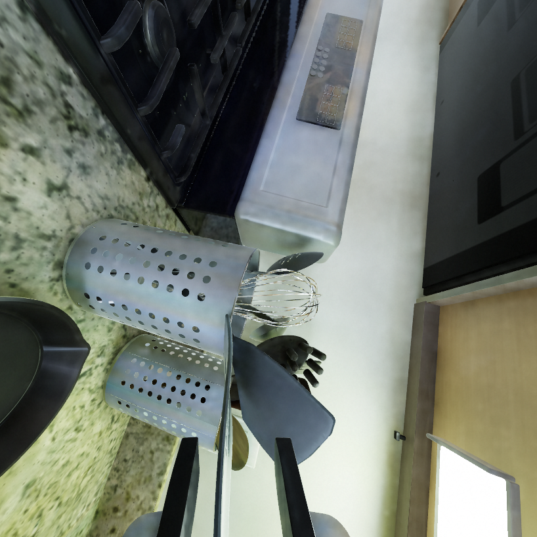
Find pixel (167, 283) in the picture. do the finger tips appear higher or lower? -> The finger tips are lower in the picture.
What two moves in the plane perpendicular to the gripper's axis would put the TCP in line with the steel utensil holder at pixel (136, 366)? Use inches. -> Move the gripper 5.8 inches left and 3.2 inches down.
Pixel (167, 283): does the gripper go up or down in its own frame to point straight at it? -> To aim directly at pixel (167, 283), the end effector must shift, in its own frame, up.
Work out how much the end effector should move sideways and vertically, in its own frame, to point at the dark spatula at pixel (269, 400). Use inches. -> The alignment correction needed for the dark spatula at pixel (269, 400) in gripper coordinates is 1.2 inches right and 1.8 inches down.
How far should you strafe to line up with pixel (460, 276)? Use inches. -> I'd say 14.0 inches right.
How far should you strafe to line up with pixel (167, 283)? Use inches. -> I'd say 2.4 inches left.
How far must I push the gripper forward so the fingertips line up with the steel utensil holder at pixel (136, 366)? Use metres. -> Estimated 0.192 metres.
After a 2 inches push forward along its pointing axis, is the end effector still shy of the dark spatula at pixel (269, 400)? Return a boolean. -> true
